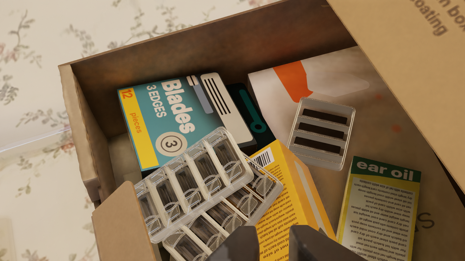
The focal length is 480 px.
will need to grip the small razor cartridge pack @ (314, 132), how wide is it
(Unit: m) 0.043
